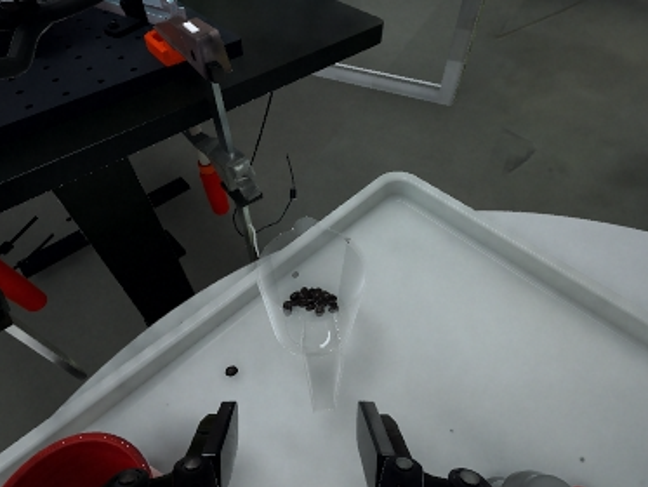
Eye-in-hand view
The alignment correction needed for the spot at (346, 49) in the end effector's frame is two inches right and nine inches up.
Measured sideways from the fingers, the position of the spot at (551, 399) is eight inches right.
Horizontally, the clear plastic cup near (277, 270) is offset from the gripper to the left.
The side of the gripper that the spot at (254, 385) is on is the left.
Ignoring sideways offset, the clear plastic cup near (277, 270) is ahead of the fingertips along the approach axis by six inches.
